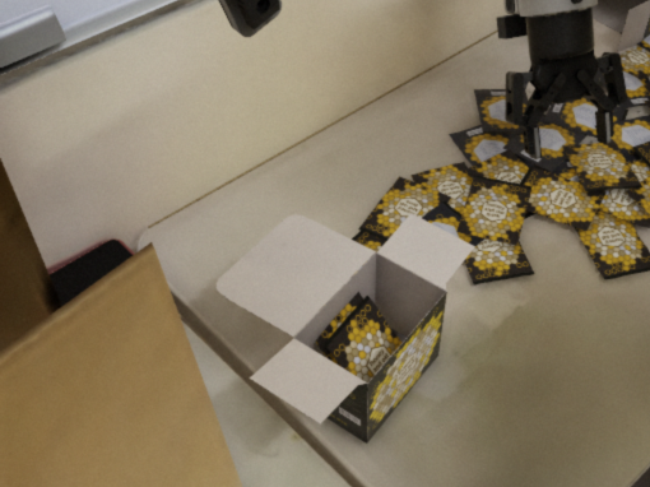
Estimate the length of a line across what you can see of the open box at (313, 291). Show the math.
Real span ≈ 22.7 cm
Opposite edges: (244, 255), (438, 356)
Span in pixels = √((438 - 244)² + (356 - 255)²) = 219 px
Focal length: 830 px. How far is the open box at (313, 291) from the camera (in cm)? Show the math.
Distance = focal length × real span / span in pixels = 830 × 22.7 / 219 = 86.0 cm
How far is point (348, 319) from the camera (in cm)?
84.0
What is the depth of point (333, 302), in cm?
81.8
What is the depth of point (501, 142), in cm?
112.7
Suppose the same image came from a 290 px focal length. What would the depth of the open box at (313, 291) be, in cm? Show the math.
Distance = focal length × real span / span in pixels = 290 × 22.7 / 219 = 30.1 cm
